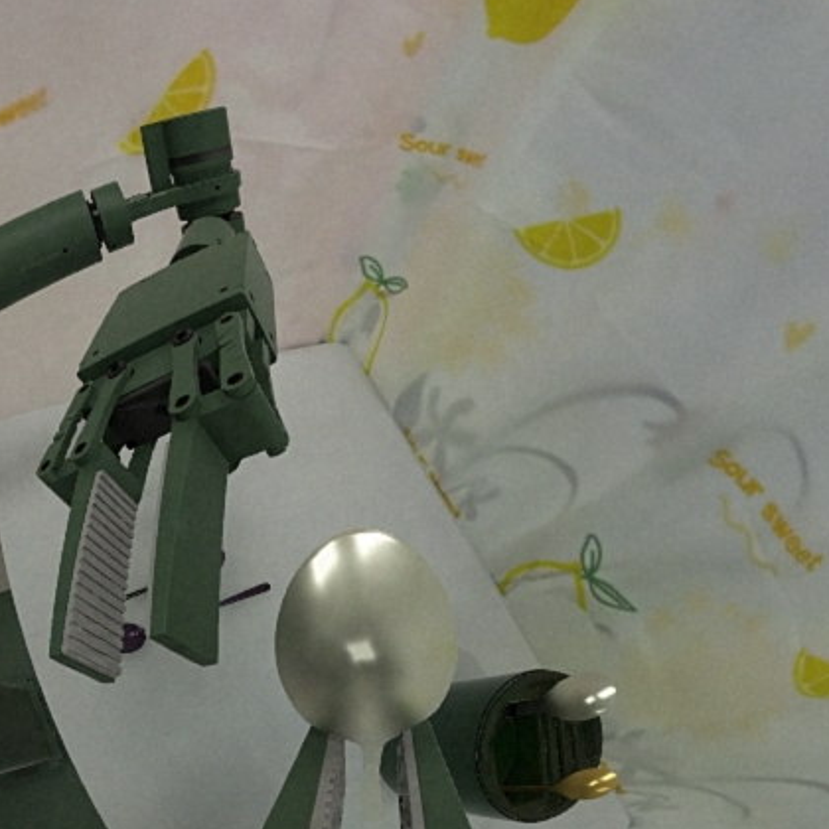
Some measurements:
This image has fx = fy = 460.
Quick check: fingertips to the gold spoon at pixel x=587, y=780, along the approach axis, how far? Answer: 185 millimetres
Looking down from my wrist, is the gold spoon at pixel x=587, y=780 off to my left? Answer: No
